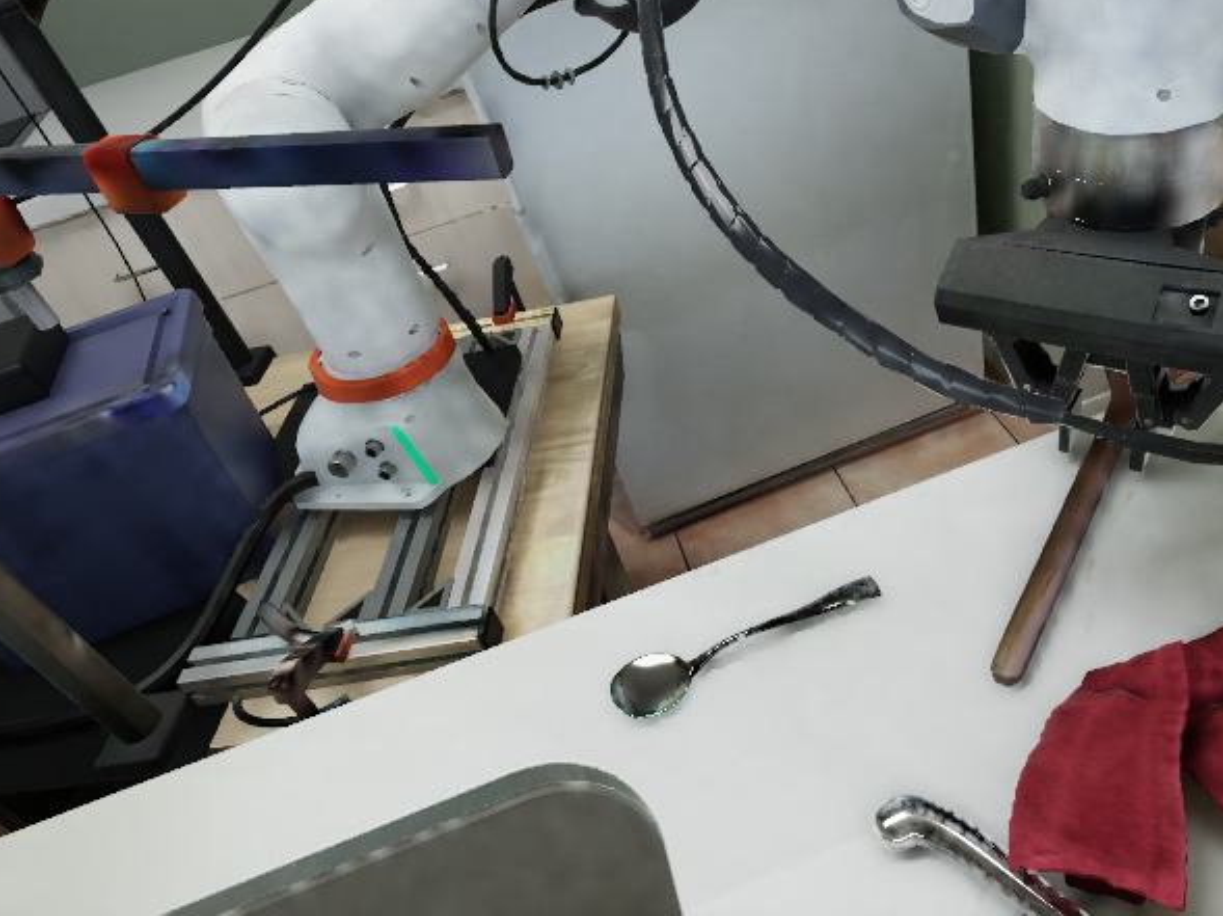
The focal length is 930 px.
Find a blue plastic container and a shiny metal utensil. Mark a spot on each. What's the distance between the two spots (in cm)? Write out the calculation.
Blue plastic container: at (98, 374), depth ≈ 83.7 cm
Shiny metal utensil: at (655, 688), depth ≈ 50.3 cm
Offset in the image plane ≈ 56.0 cm
Depth offset = 83.7 - 50.3 = 33.4 cm
Distance = √(offset in the image plane² + depth offset²) = √(56.0² + 33.4²) = 65.2 cm
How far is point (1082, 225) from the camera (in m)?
0.42
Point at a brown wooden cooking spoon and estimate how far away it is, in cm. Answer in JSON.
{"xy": [1057, 559], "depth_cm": 50.1}
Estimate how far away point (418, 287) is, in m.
0.85
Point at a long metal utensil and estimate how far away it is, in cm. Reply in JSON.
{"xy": [943, 836], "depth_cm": 40.2}
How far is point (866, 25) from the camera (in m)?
1.40
